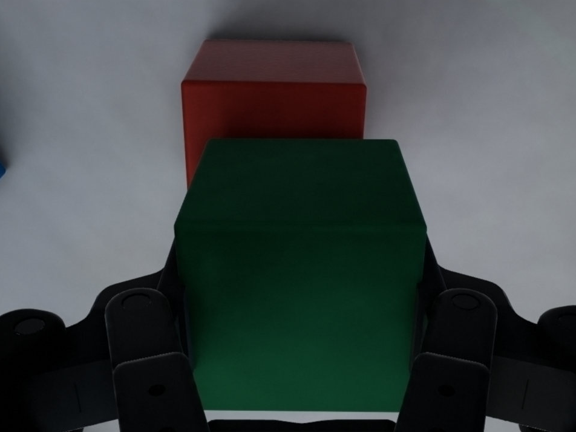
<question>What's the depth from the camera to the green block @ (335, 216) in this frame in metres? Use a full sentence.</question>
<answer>The picture puts the green block @ (335, 216) at a depth of 0.132 m.</answer>
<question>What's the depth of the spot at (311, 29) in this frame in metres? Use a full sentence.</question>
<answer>The picture puts the spot at (311, 29) at a depth of 0.217 m.</answer>
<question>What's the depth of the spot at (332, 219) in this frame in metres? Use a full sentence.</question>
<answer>The picture puts the spot at (332, 219) at a depth of 0.131 m.</answer>
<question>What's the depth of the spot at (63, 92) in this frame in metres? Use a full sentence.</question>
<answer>The picture puts the spot at (63, 92) at a depth of 0.228 m.</answer>
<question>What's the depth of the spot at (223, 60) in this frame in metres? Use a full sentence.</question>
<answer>The picture puts the spot at (223, 60) at a depth of 0.194 m.</answer>
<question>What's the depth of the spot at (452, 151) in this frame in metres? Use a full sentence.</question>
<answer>The picture puts the spot at (452, 151) at a depth of 0.237 m.</answer>
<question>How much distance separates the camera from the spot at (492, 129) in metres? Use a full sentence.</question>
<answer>The range from the camera to the spot at (492, 129) is 0.233 m.</answer>
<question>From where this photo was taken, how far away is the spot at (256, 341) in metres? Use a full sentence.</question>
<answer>From the look of it, the spot at (256, 341) is 0.142 m from the camera.</answer>
